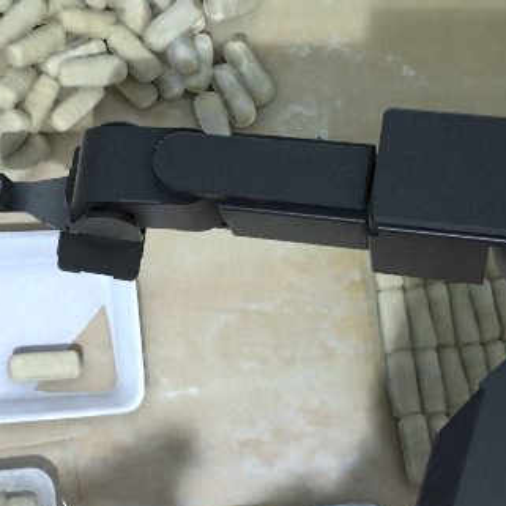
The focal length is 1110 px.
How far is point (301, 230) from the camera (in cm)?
76.7
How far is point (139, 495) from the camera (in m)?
1.006
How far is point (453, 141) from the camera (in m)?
0.698
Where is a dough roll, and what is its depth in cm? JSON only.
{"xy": [145, 73], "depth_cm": 105.0}
